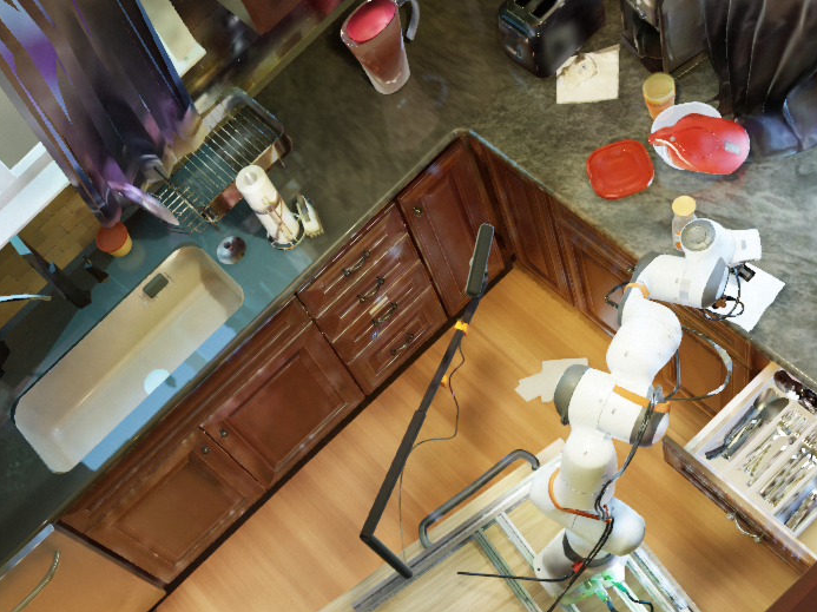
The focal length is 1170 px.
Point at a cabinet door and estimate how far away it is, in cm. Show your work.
Location: (283, 432)
Opposite edges: (234, 457), (338, 359)
Size in the image = sqrt((338 - 234)**2 + (457 - 359)**2) = 143 px
Physical size ~ 43.2 cm
Distance = focal length * physical size / size in the image = 1170 * 43.2 / 143 = 353.5 cm
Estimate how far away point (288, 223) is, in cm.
312.2
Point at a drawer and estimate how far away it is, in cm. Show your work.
Location: (423, 318)
Opposite edges: (357, 379), (439, 302)
Size in the image = sqrt((439 - 357)**2 + (379 - 302)**2) = 112 px
Physical size ~ 36.1 cm
Distance = focal length * physical size / size in the image = 1170 * 36.1 / 112 = 377.1 cm
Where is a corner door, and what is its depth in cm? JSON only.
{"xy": [432, 218], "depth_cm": 338.1}
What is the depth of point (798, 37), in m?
2.62
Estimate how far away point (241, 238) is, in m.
3.25
